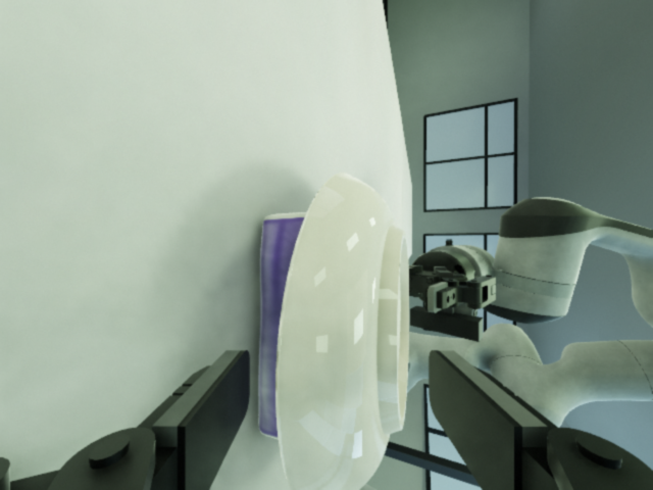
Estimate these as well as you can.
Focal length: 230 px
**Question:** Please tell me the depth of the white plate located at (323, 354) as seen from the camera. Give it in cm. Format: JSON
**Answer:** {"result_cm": 7.7}

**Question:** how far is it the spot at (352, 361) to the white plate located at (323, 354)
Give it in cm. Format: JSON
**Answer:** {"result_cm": 1.2}

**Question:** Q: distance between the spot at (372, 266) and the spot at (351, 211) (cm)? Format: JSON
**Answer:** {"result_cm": 2.5}

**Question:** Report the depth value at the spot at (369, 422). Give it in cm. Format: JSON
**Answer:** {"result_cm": 8.9}

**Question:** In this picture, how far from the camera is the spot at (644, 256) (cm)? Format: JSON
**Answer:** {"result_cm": 32.4}

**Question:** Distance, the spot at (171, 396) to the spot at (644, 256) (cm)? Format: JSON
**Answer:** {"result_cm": 54.7}

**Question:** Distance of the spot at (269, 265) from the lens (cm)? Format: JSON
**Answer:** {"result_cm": 12.7}

